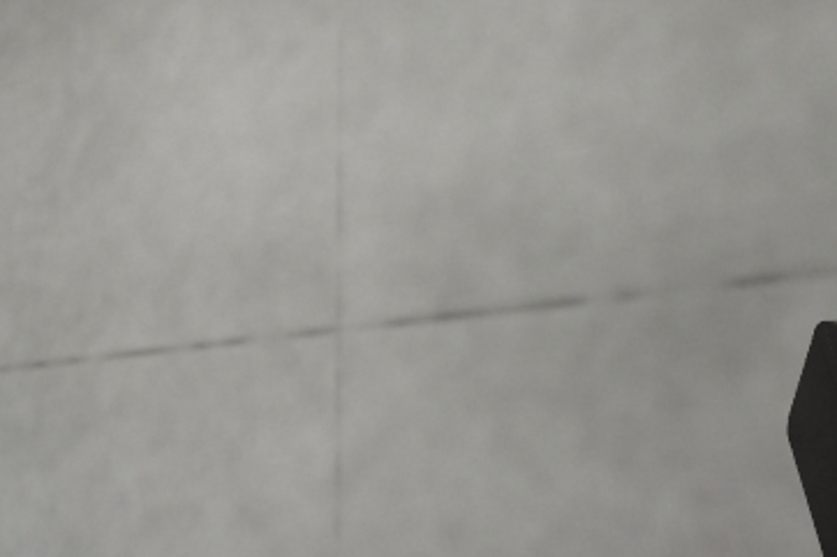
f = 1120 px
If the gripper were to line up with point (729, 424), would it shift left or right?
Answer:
Right!
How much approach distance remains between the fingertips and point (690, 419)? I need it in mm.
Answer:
Around 263 mm to go.
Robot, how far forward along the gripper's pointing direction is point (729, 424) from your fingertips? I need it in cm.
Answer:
Around 25.5 cm to go.
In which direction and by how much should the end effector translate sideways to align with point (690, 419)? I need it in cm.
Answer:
Estimate: 16.0 cm to the right.
